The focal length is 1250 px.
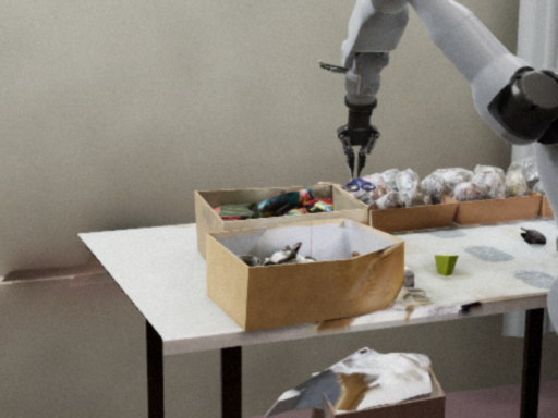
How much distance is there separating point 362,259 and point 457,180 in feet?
2.876

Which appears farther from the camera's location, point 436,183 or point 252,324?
point 436,183

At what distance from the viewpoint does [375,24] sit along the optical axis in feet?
7.966

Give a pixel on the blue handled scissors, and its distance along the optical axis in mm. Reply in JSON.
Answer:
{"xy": [360, 183], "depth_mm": 2755}

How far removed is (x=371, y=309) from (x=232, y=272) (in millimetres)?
297

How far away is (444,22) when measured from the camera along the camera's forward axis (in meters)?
2.227

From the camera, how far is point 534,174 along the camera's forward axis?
3.356m

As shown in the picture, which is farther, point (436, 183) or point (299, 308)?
point (436, 183)

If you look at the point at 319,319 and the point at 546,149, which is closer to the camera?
the point at 546,149

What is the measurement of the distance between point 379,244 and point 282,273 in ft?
1.029

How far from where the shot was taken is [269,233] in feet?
8.635

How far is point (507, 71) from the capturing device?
2.185 m

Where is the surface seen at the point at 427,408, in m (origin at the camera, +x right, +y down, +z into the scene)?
(0.282, 0.379, 2.372)

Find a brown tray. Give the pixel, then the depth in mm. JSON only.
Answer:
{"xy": [523, 210], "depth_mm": 3203}

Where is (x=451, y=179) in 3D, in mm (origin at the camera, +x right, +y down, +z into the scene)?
(447, -78, 3243)

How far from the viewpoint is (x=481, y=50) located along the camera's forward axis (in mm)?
2206

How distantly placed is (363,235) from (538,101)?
2.017 ft

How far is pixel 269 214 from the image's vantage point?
2.888 metres

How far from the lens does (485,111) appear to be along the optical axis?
2.222m
